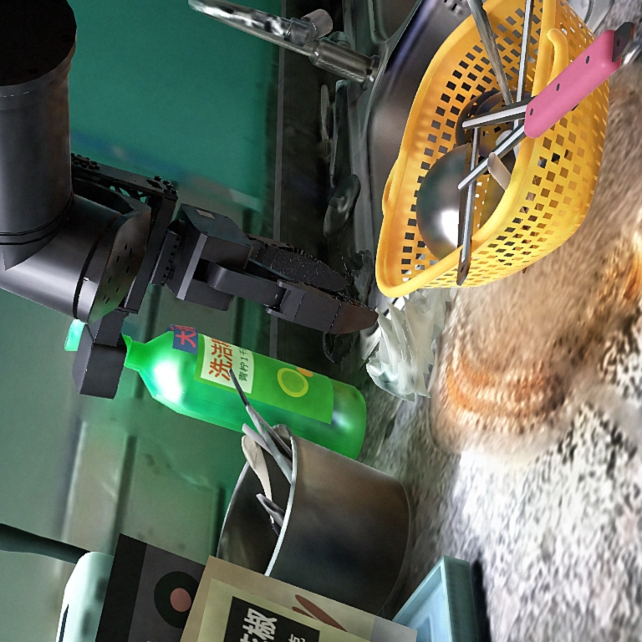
<question>Which is at less depth: the pink handled steel ladle at column 551, row 106 or the crumpled pale wad at column 393, row 360?</question>
<answer>the pink handled steel ladle</answer>
<question>What is the distance between the camera and the steel tap at column 319, row 21 (cm)? A rough figure will do. Don't use digits.</question>
<answer>one hundred twenty-six centimetres</answer>
<question>What depth would a depth sensor at the camera report for the long thin utensil at column 486, row 28 (cm)? A rough figure will do. Don't use digits.</question>
<answer>ninety-one centimetres</answer>
<question>For this image, determine the depth of the long grey metal utensil at column 465, row 263. Answer in cm. A rough figure will do. Don't use digits.</question>
<answer>seventy-seven centimetres</answer>
<question>How far does the long thin grey rod at column 282, row 463 lie from the point of view of this shot (cm)? A rough figure will do. Don't use digits.</question>
<answer>ninety-seven centimetres</answer>
<question>From this vantage point, how far off is the long silver metal utensil at column 531, row 4 (cm)? A rough figure will do. Don't use digits.</question>
<answer>eighty-five centimetres</answer>
<question>how far away is the spot at pixel column 214, row 602 from the camera in this shot
Answer in cm. A rough figure will do. Don't use digits.</question>
<answer>seventy-five centimetres</answer>
